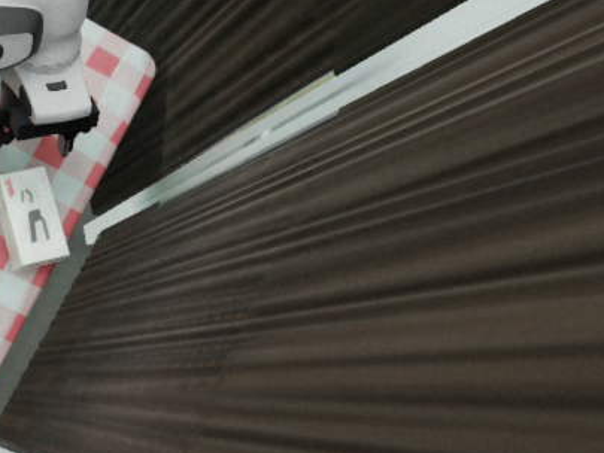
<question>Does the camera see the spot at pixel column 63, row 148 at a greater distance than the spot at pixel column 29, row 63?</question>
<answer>yes</answer>
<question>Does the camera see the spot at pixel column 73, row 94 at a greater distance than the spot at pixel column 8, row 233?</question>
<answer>no</answer>
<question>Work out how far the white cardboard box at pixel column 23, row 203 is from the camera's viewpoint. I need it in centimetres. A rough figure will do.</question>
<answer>approximately 106 cm</answer>
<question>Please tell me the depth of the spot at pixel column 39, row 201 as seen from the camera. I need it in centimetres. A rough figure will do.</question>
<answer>approximately 107 cm</answer>
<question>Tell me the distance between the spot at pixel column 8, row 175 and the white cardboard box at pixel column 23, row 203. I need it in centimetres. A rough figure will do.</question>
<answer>approximately 4 cm</answer>
